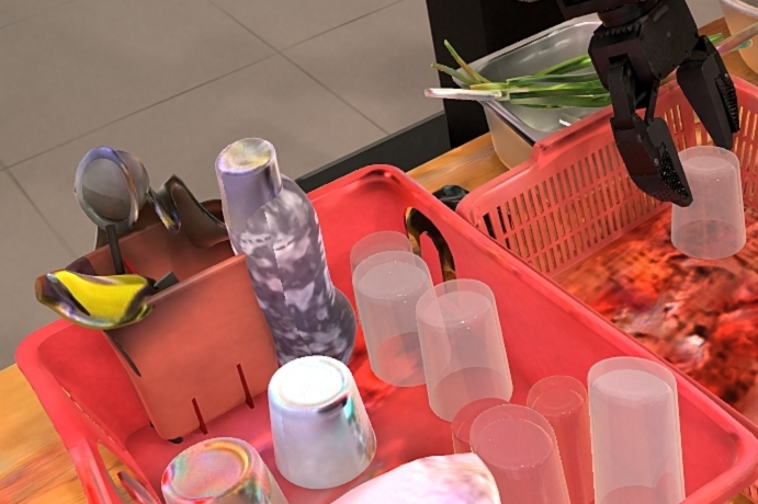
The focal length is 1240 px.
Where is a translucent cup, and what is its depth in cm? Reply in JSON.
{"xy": [629, 468], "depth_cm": 79.8}
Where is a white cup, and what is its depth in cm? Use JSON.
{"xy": [319, 423], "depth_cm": 87.3}
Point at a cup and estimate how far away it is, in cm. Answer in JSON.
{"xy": [207, 477], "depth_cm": 83.6}
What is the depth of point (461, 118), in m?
1.710
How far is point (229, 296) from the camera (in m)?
0.903
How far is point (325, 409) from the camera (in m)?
0.871
